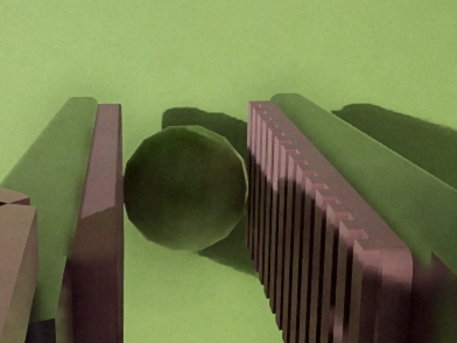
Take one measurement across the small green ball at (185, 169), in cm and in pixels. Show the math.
Real size ≈ 1.6 cm
Opposite edges: (185, 126), (185, 250)
Apparent size = 250 − 126 = 124 px
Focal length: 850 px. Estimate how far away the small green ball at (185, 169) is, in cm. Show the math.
Distance = focal length × real size ÷ apparent size = 850 × 1.6 ÷ 124 = 11.0 cm
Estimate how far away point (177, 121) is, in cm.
12.9
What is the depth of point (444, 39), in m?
0.127
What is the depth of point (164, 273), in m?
0.132
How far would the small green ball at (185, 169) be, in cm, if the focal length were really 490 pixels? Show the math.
Distance = focal length × real size ÷ apparent size = 490 × 1.6 ÷ 124 = 6.3 cm
